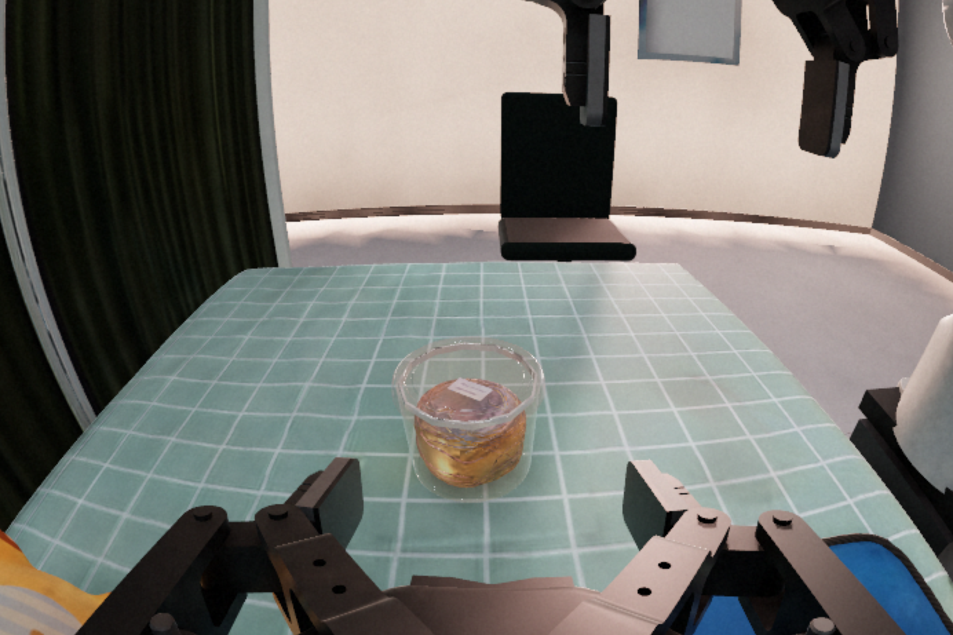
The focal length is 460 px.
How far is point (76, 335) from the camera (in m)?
0.47
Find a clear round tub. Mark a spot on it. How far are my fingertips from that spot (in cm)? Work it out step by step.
Where the fingertips would meet: at (493, 482), depth ≈ 14.6 cm
Clear round tub: at (438, 457), depth ≈ 23.5 cm
Forward = object depth - fingertip depth = 23.5 - 14.6 = 8.9 cm
Right of the fingertips ≈ -3.2 cm
Down from the fingertips ≈ 1.9 cm
Straight-line distance = √(forward² + right² + down²) = √(8.9² + (-3.2)² + 1.9²) = 9.6 cm
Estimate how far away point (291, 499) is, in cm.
11.1
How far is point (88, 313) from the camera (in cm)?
49.9
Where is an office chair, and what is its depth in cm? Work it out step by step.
Position in the image: (576, 192)
Edges: (499, 177), (612, 177)
Size in pixels = 612 - 499 = 113 px
Real size ≈ 41.5 cm
Distance from the camera = focal length × real size / size in pixels = 460 × 41.5 / 113 = 168.9 cm
